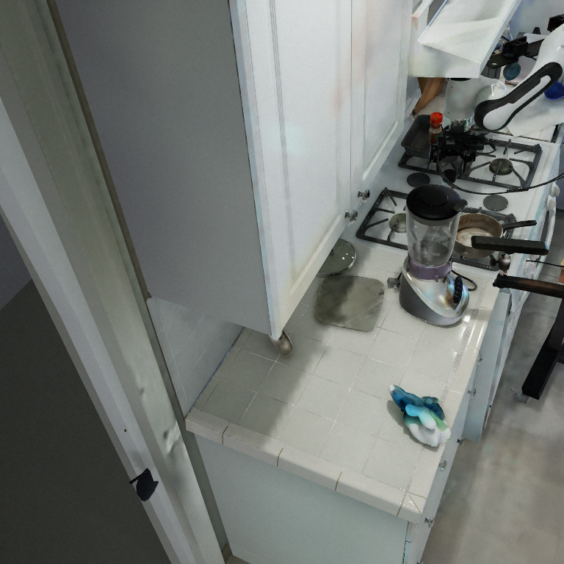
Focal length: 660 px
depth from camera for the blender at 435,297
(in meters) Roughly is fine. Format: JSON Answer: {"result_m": 1.8}
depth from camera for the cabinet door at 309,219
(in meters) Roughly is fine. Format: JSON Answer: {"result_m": 1.2}
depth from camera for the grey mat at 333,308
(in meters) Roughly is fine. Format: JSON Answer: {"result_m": 1.9}
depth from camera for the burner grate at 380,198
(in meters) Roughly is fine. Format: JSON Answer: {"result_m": 2.3}
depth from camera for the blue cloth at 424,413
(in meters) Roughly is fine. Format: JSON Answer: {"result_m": 1.6}
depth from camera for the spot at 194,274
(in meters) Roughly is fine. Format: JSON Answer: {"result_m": 1.3}
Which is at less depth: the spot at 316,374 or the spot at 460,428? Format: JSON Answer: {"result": "spot at 316,374"}
